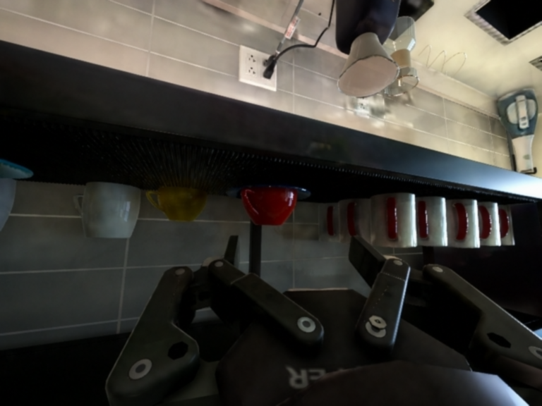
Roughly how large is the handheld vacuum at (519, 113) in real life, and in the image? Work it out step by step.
Actual span ≈ 24.0 cm
Edges: (513, 91), (525, 135)
Span in the image = sqrt((525 - 513)^2 + (135 - 91)^2) = 46 px
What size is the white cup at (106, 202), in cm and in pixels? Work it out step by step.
Actual span ≈ 9.5 cm
Edges: (106, 182), (106, 238)
Span in the image = 238 - 182 = 56 px
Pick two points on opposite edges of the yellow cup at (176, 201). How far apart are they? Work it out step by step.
Actual span ≈ 6.7 cm
Edges: (176, 186), (176, 221)
Span in the image = 221 - 186 = 35 px
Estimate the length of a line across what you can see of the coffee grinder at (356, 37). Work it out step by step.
Actual span ≈ 14.0 cm
Edges: (335, 37), (388, 37)
Span in the image = 388 - 335 = 53 px
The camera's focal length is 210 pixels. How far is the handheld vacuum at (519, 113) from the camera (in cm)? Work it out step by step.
Depth = focal length * actual span / span in the image = 210 * 24.0 / 46 = 109.6 cm
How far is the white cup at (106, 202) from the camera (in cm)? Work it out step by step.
Depth = focal length * actual span / span in the image = 210 * 9.5 / 56 = 35.6 cm
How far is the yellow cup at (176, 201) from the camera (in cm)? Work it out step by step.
Depth = focal length * actual span / span in the image = 210 * 6.7 / 35 = 40.2 cm
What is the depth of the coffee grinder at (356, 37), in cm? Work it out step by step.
Depth = focal length * actual span / span in the image = 210 * 14.0 / 53 = 55.5 cm
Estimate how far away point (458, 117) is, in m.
1.014
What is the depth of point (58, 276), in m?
0.397
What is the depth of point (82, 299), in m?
0.406
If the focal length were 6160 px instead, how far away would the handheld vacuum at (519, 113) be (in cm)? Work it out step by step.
Depth = focal length * actual span / span in the image = 6160 * 24.0 / 46 = 3213.9 cm
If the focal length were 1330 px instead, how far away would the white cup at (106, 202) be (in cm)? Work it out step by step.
Depth = focal length * actual span / span in the image = 1330 * 9.5 / 56 = 225.6 cm
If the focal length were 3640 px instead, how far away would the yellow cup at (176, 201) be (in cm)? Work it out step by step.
Depth = focal length * actual span / span in the image = 3640 * 6.7 / 35 = 696.8 cm
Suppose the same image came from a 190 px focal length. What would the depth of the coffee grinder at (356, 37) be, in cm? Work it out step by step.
Depth = focal length * actual span / span in the image = 190 * 14.0 / 53 = 50.2 cm
